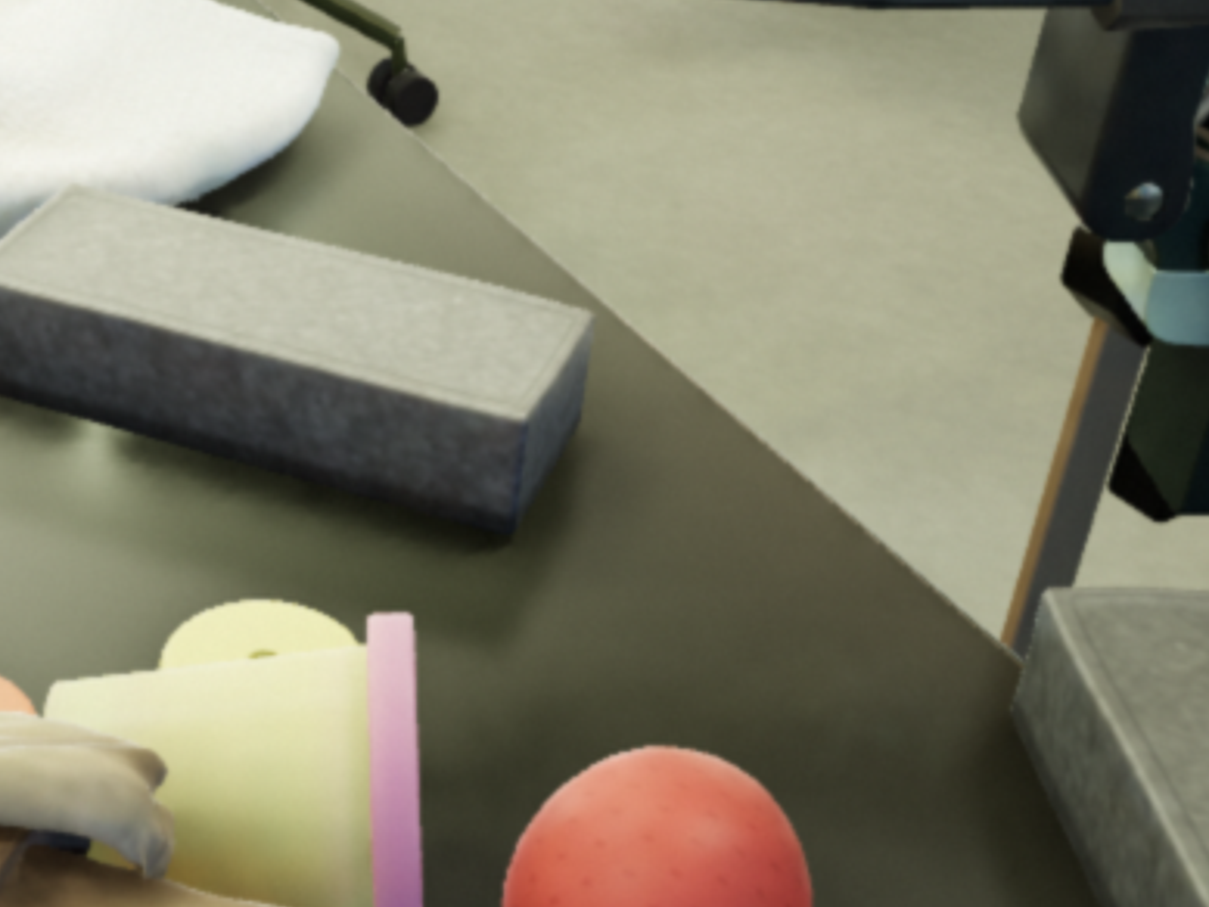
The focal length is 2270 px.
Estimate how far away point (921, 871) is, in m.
0.392
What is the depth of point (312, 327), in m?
0.469
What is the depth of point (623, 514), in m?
0.475
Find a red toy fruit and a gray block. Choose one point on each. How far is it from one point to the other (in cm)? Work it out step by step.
Red toy fruit: pixel (713, 865), depth ≈ 32.7 cm
Gray block: pixel (116, 299), depth ≈ 47.1 cm
Gap across the image ≈ 14.3 cm
Depth gap = 47.1 - 32.7 = 14.4 cm
Total distance = √(gap across the image² + depth gap²) = √(14.3² + 14.4²) = 20.3 cm
